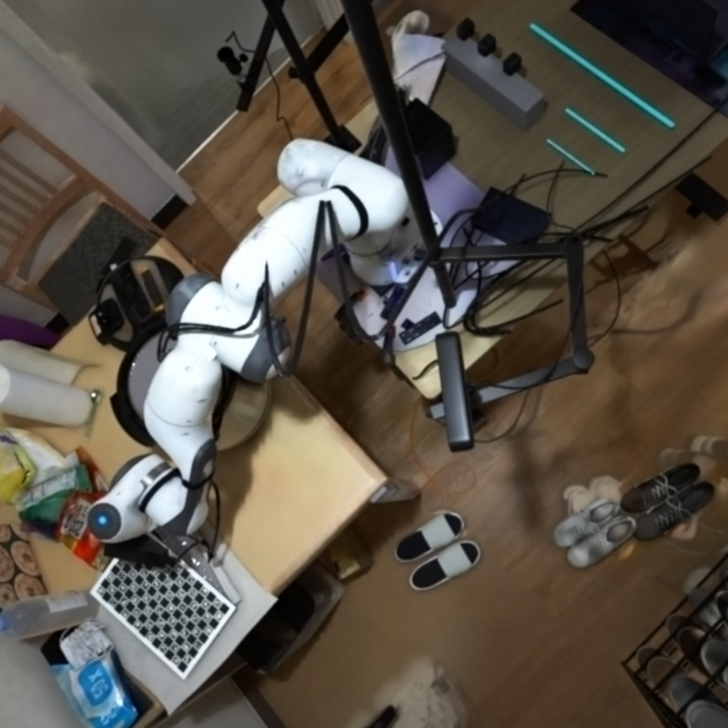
what is distance of the laptop at pixel (x=714, y=6) to the camera
Report lengths in m. Leave out the unit. 1.17
From the camera's point of view, how much farther is the slide slipper at pixel (x=443, y=564) than the green snack bag at pixel (x=50, y=499)? Report lengths in m. Leave out the unit. 0.47
I want to know how far the blue wet wipes pack at pixel (x=94, y=706) is from the camera. Report lengths in m. Leave out the unit. 1.36
Checking: how far is the white paper towel roll at pixel (x=45, y=396) from my camera right now? Report lengths in m. Leave out the unit. 1.45
Depth estimate for the wooden chair at pixel (x=75, y=299), please. Report lengths in m. Leave out the unit. 2.06
Okay, the spot at pixel (x=375, y=534) versus the spot at pixel (x=165, y=674): which one's closer to the camera? spot at pixel (x=165, y=674)
What's the range from the camera to the spot at pixel (x=615, y=268)? Report lengths in m. Leave out the unit. 2.14
